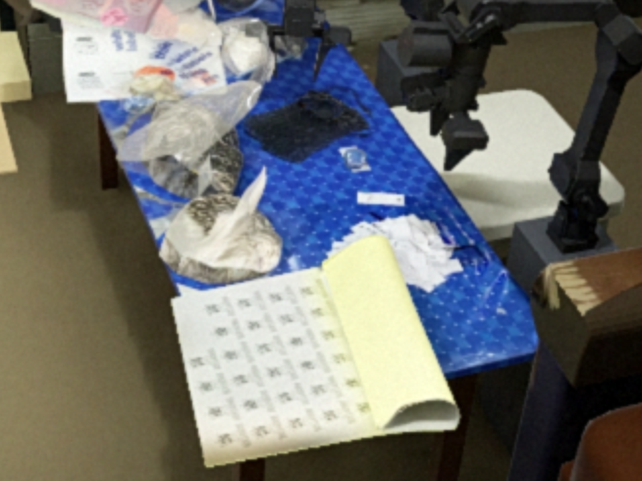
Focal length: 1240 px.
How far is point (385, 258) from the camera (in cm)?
190.0
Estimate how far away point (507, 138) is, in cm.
235.4
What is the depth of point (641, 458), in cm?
170.5
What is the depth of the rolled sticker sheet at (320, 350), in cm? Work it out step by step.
Physical span ≈ 34.4 cm
Edges: (188, 379), (424, 329)
Span in the image = sqrt((424 - 188)^2 + (379 - 329)^2) = 241 px
Distance = focal length * physical span / span in the image = 1240 * 34.4 / 241 = 177.0 cm
